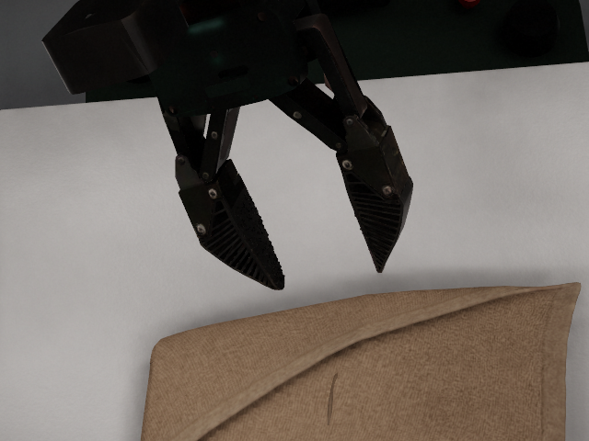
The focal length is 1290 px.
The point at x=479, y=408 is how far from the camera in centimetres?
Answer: 81.0cm
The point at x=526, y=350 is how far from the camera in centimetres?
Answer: 83.5cm
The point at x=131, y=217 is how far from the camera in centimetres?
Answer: 93.9cm
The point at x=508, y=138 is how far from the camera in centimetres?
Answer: 95.4cm
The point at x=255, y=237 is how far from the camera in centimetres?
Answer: 71.2cm
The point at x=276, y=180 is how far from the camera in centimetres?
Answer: 94.7cm
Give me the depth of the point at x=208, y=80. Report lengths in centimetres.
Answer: 64.2cm
